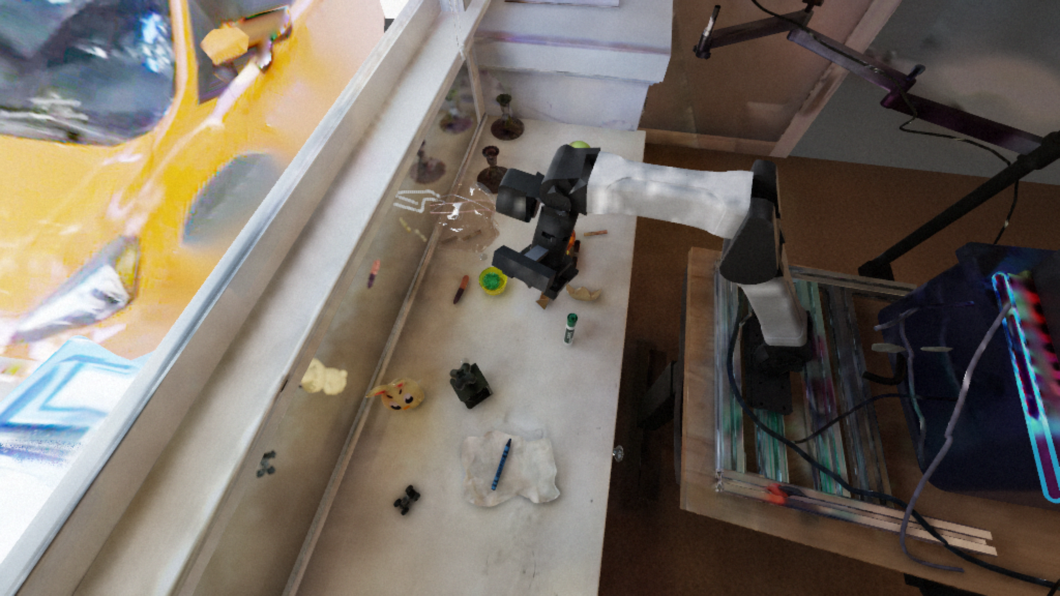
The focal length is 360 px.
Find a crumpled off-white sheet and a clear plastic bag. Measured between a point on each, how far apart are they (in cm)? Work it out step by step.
Crumpled off-white sheet: pixel (535, 460), depth ≈ 58.8 cm
Clear plastic bag: pixel (470, 205), depth ≈ 73.4 cm
Offset across the image ≈ 47.2 cm
Depth offset = 73.4 - 58.8 = 14.6 cm
Total distance = √(offset across the image² + depth offset²) = √(47.2² + 14.6²) = 49.4 cm
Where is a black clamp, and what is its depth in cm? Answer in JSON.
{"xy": [476, 392], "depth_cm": 60.8}
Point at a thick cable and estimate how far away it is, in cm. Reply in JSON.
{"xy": [840, 479], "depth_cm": 61.6}
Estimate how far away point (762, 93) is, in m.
1.83
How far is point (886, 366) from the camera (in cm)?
75.2
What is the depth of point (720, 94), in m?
1.88
